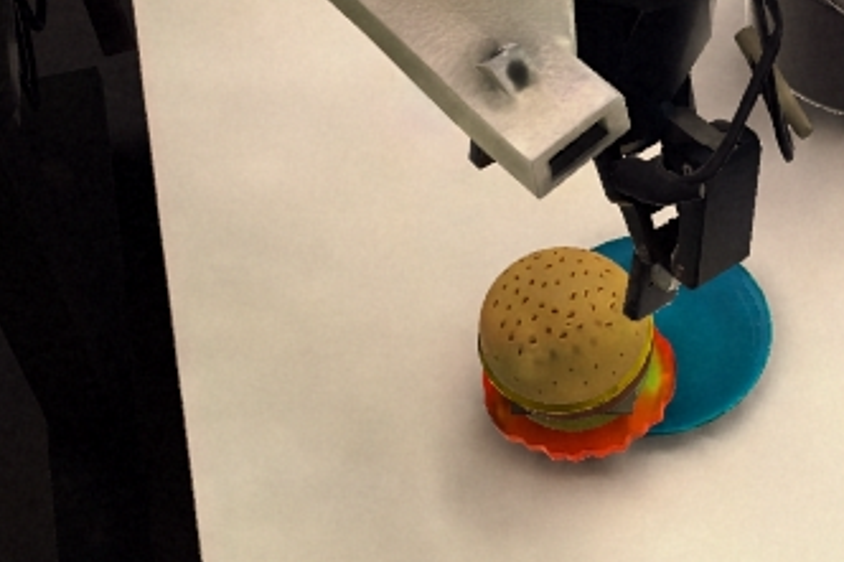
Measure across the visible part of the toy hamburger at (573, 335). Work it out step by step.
Real size: about 8.4 cm
Opposite edges: (561, 246), (591, 455)
Size in pixels = sqrt((591 - 561)^2 + (455 - 246)^2) = 211 px
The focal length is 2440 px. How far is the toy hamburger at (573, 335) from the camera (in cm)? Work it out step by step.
Distance from the camera = focal length * real size / size in pixels = 2440 * 8.4 / 211 = 97.1 cm
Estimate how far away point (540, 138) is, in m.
0.73
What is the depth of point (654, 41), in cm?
80.6
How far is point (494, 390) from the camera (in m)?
1.00
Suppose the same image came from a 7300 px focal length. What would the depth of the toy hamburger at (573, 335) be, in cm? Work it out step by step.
Distance from the camera = focal length * real size / size in pixels = 7300 * 8.4 / 211 = 290.6 cm
